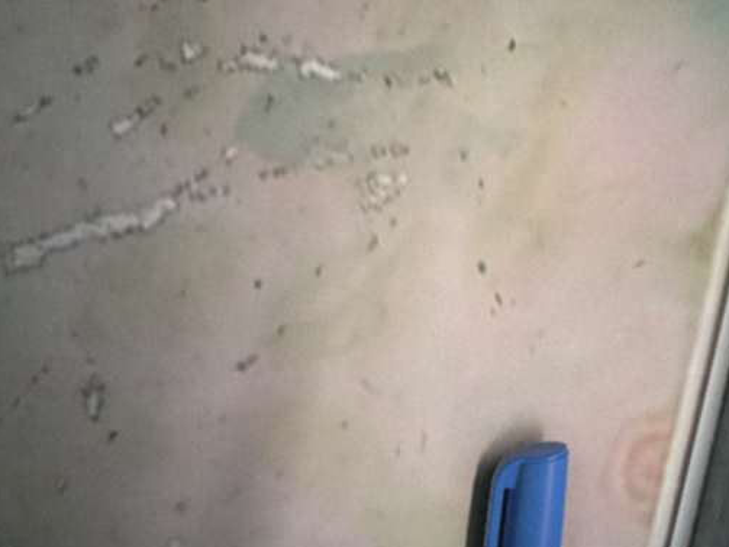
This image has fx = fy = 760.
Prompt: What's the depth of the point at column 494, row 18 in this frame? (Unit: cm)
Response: Around 16.6 cm

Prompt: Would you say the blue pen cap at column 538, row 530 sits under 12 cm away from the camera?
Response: No

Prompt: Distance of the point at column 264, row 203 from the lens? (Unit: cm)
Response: Around 16.0 cm

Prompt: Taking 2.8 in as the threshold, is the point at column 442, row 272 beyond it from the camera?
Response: Yes

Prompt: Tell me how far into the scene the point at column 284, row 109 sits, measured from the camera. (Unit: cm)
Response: Around 15.9 cm

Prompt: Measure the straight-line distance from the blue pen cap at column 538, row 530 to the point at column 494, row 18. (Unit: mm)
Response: Around 114 mm

